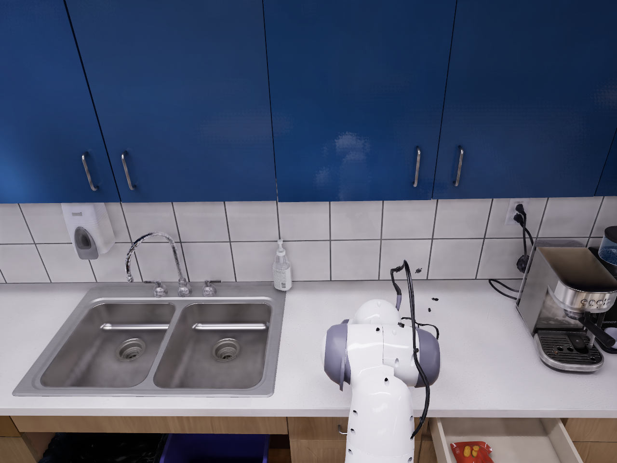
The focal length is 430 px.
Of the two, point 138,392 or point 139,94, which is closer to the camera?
point 139,94

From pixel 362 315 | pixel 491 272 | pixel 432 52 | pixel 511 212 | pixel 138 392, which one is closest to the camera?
pixel 362 315

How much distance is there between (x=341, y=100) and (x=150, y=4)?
0.49 meters

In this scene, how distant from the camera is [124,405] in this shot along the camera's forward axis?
4.369 ft

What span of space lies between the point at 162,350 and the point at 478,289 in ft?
4.08

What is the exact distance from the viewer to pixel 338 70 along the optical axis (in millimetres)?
1048

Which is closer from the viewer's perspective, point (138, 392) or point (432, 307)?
point (138, 392)

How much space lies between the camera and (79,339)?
1.66m

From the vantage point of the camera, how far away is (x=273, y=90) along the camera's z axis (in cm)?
107.8

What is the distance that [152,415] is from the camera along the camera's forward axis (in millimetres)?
1338

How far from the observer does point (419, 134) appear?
44.14 inches

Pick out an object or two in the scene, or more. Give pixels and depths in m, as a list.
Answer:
- drip tray grid (584, 359): 1.374 m

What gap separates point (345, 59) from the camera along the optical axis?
103.5 centimetres

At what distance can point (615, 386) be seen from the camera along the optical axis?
1.33 meters

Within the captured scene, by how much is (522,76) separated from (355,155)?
0.44 meters

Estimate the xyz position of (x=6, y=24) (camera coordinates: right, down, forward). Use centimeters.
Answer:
(-71.3, -48.9, 102.2)

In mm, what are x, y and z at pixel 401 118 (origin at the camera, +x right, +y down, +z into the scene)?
(237, -288, 1102)

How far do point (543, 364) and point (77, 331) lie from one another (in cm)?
166.4
